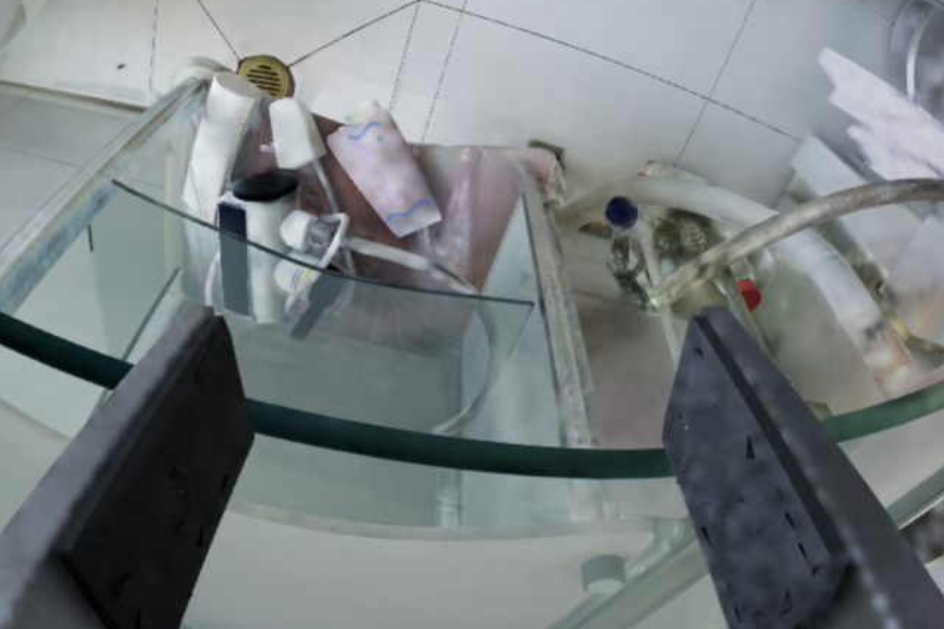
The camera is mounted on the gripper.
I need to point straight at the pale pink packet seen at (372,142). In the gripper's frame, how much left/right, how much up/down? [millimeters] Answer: You'd move 87 millimeters to the left and 64 millimeters down.
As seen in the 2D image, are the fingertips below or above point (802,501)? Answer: In the 2D image, the fingertips are above point (802,501).
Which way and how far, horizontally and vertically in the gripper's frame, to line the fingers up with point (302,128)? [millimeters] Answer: The sideways and vertical offset from the gripper's axis to point (302,128) is 146 millimeters to the left and 45 millimeters down.
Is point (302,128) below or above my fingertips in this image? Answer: Point (302,128) appears above the fingertips in the image.
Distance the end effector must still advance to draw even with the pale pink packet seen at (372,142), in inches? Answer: Approximately 17 inches.
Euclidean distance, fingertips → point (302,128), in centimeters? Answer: About 44 centimeters straight-line.
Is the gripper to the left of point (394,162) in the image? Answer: No.
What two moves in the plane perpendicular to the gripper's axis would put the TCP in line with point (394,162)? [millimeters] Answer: To center point (394,162) on the tool axis, the gripper moves 68 millimeters to the left and 84 millimeters down.
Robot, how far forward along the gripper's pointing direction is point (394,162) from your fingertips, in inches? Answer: I'd say 17 inches.
